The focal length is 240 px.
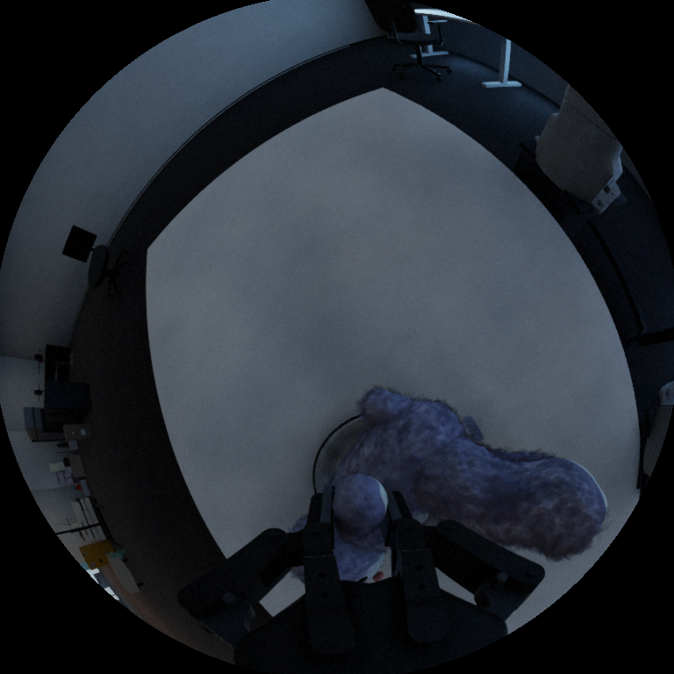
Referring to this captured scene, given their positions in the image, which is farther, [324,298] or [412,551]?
[324,298]

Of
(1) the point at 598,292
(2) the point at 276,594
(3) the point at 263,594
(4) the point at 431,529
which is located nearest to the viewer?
(3) the point at 263,594

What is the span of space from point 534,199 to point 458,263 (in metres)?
0.194

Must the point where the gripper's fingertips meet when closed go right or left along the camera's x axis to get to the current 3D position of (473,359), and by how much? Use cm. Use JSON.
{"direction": "right", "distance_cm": 14.6}

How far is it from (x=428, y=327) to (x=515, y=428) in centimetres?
16.8

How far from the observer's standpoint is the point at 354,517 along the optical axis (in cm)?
8.6

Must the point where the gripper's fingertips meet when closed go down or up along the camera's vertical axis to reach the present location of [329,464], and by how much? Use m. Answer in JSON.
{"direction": "down", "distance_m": 0.057}

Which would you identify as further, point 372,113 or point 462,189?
point 372,113

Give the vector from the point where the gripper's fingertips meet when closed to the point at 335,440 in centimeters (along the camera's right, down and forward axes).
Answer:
(-1.3, 2.2, 14.1)

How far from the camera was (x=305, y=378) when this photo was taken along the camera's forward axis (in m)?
0.301

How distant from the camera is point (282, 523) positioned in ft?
0.920

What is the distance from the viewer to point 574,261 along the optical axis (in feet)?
0.665

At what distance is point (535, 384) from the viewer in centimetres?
21.0

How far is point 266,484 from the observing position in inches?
11.70

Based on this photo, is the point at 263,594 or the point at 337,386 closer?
the point at 263,594

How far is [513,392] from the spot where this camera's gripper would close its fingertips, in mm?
223

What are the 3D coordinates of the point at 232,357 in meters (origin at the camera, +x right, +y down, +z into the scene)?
(-0.163, 0.032, 0.343)

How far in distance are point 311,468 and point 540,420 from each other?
30.1 cm

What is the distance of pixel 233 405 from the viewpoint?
1.086 ft

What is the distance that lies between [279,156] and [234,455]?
577 mm

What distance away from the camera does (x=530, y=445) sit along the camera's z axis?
20.0 centimetres

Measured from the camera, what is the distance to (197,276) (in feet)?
1.318

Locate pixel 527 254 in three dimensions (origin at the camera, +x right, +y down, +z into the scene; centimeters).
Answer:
(25.3, -10.9, 23.0)

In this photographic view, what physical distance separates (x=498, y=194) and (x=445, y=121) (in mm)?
213

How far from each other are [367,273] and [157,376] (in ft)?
1.563

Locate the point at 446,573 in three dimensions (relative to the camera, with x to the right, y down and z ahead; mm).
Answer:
(51, 110, 61)

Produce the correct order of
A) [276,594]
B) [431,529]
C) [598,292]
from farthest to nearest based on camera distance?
[276,594] → [598,292] → [431,529]
